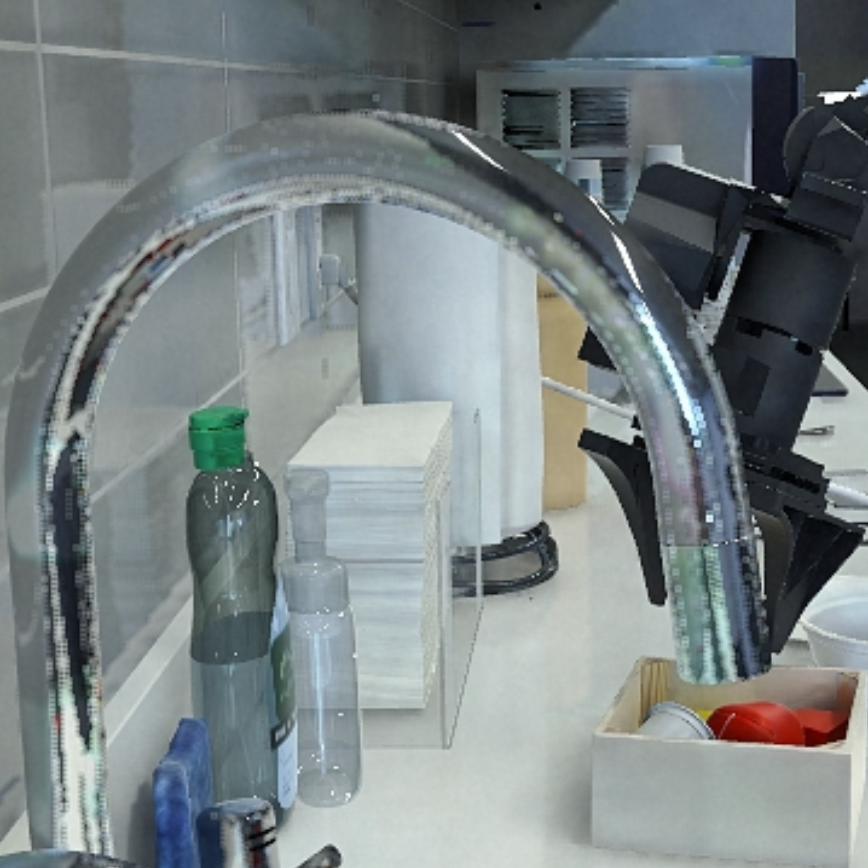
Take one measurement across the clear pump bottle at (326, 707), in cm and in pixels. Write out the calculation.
True size ≈ 10.6 cm
Endpoints: (323, 614), (330, 807)
Size in the image = √((330 − 323)² + (807 − 614)²) = 193 px
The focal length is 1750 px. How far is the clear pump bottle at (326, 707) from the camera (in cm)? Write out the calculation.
Depth = focal length × true size ÷ size in the image = 1750 × 10.6 ÷ 193 = 96.1 cm
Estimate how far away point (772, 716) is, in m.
0.94
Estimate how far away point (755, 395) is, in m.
0.82
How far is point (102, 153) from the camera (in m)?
0.84
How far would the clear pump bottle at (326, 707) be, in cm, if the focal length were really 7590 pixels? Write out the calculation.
Depth = focal length × true size ÷ size in the image = 7590 × 10.6 ÷ 193 = 416.9 cm
